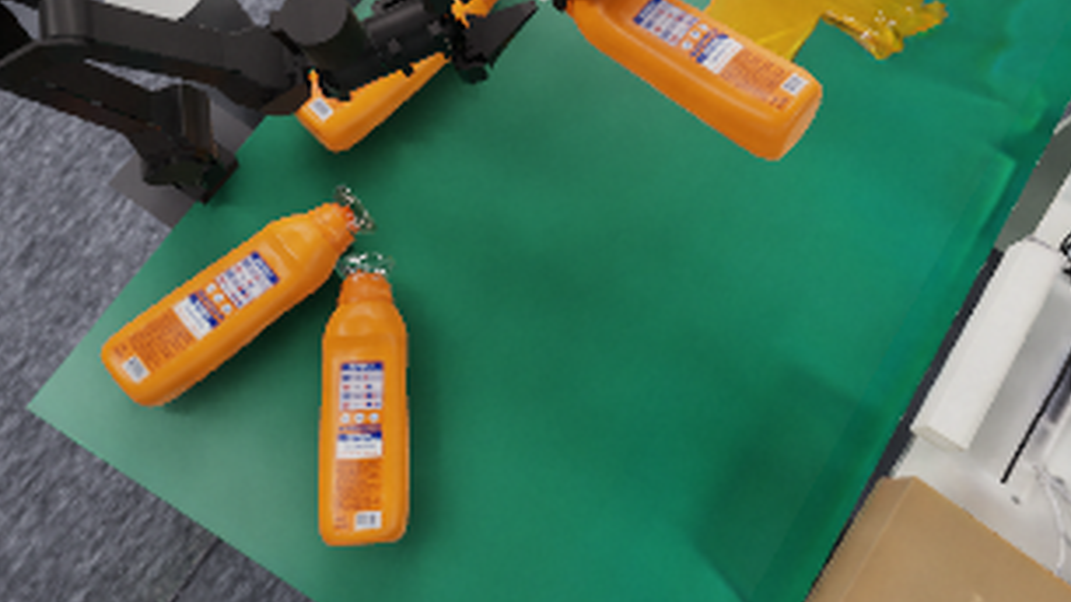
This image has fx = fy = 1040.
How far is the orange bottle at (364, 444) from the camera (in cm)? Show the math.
Actual size ~ 26.7 cm
Endpoints: (364, 277), (364, 542)
Apparent size = 542 - 277 = 265 px
Distance = focal length * actual size / apparent size = 1040 * 26.7 / 265 = 104.8 cm
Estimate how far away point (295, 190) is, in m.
1.175
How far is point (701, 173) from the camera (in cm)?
123.7
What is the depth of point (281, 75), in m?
0.944
